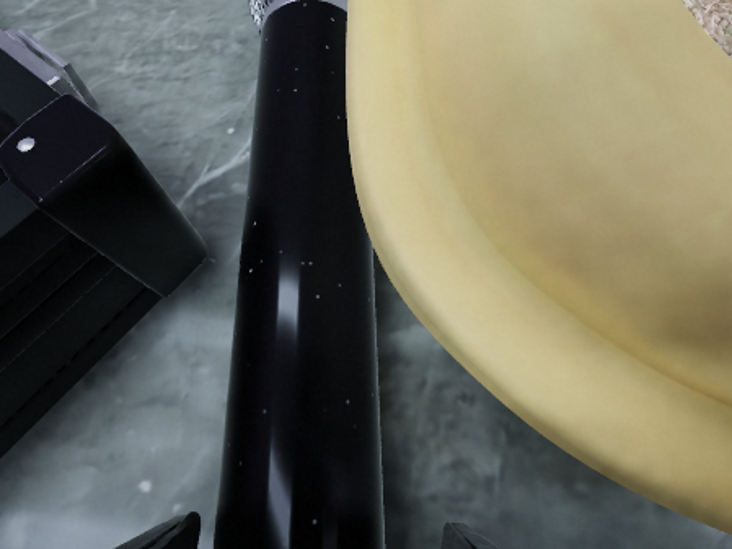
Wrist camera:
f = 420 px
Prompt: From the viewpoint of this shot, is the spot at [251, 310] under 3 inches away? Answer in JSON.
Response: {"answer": false}

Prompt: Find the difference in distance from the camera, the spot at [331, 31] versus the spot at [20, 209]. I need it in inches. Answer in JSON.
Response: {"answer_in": 1.9}

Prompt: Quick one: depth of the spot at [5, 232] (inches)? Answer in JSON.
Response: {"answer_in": 3.2}

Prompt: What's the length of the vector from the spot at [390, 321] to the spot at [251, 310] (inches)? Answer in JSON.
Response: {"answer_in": 2.1}

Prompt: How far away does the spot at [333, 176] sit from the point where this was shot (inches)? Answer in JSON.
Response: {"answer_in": 4.5}

